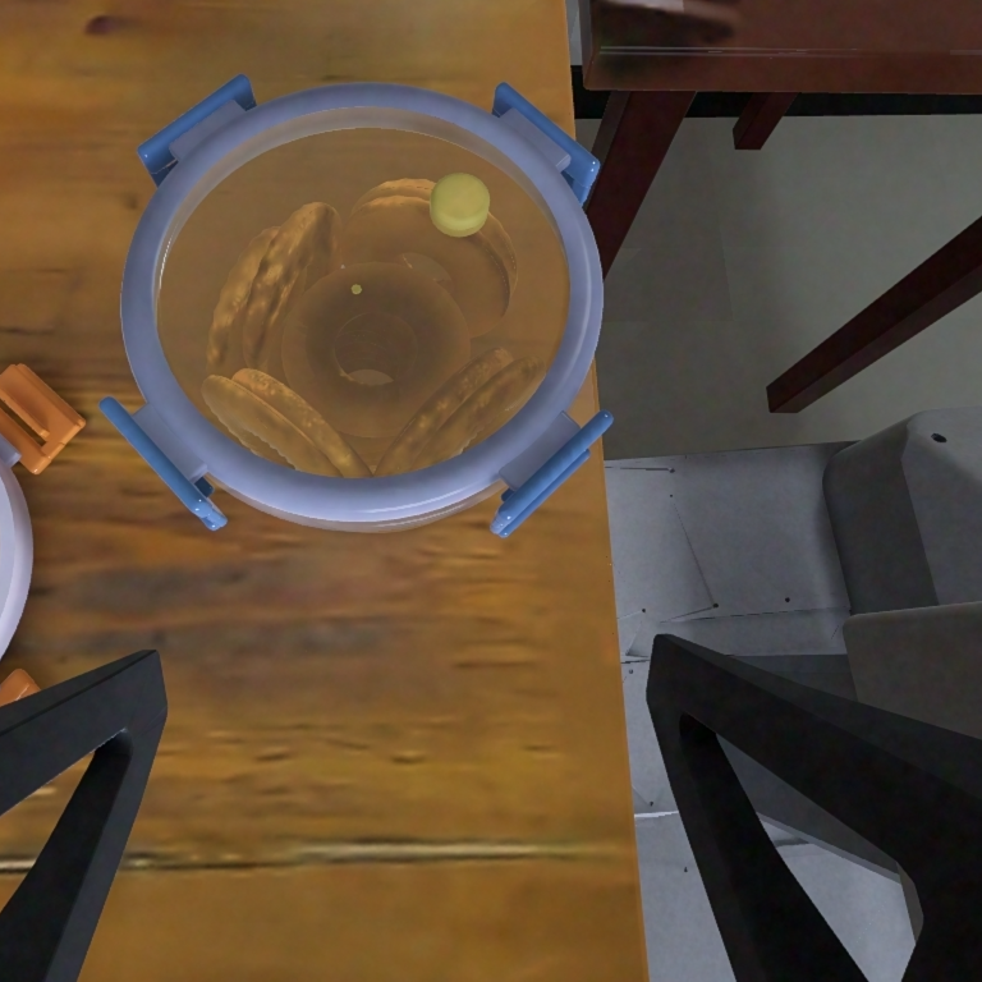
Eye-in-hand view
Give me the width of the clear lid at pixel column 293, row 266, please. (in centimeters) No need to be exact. About 12 centimeters.
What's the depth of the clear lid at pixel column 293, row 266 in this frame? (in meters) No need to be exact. About 0.16 meters.
